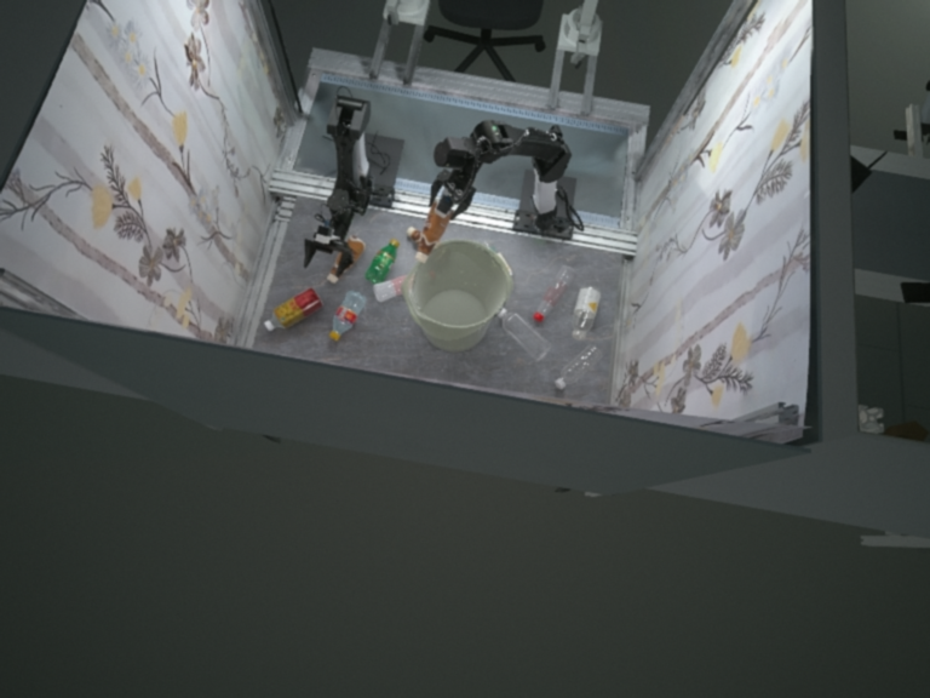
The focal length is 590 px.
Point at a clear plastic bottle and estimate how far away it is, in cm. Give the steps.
Pixel: (522, 329)
Edges: (504, 313), (545, 354)
Span in the image = √((545 - 504)² + (354 - 313)²) = 58 px
Real span ≈ 18.2 cm
Depth = focal length · real span / span in the image = 590 · 18.2 / 58 = 185.1 cm
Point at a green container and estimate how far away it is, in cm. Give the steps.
Pixel: (472, 279)
Edges: (420, 324), (493, 251)
Span in the image = √((493 - 420)² + (324 - 251)²) = 103 px
Real span ≈ 29.5 cm
Depth = focal length · real span / span in the image = 590 · 29.5 / 103 = 169.0 cm
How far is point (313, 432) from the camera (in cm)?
156.6
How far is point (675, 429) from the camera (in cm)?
85.0
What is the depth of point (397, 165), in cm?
202.7
